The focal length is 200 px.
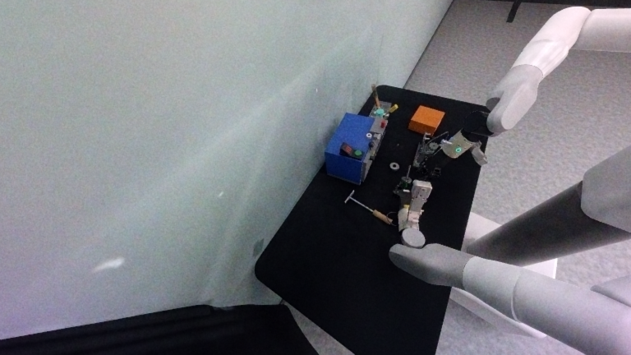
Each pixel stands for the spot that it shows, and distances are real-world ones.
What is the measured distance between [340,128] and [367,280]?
565 millimetres

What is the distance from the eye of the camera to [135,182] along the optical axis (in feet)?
0.985

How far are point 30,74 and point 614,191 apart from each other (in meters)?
1.025

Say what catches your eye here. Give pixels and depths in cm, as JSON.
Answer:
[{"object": "orange block", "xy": [428, 122], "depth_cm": 90.7}, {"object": "blue boxy machine", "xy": [347, 160], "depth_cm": 73.9}]

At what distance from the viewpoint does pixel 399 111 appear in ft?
3.450

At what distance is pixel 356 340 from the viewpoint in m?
0.577

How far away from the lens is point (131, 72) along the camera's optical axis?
0.819ft

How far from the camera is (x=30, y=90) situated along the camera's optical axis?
19.3cm

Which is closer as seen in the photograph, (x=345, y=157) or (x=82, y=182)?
(x=82, y=182)

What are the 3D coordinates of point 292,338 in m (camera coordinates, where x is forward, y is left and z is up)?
(0.989, 0.112, -0.804)

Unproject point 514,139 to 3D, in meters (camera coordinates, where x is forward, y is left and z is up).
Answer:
(1.729, -1.733, 0.332)

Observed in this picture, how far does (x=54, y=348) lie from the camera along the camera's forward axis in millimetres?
266

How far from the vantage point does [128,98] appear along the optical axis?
25.6 cm

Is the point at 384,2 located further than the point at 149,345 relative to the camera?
Yes

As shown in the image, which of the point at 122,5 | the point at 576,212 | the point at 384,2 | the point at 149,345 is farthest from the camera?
the point at 384,2

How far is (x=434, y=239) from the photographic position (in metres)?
0.695

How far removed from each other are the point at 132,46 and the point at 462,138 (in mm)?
741

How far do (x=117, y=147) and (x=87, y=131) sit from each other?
0.034 m
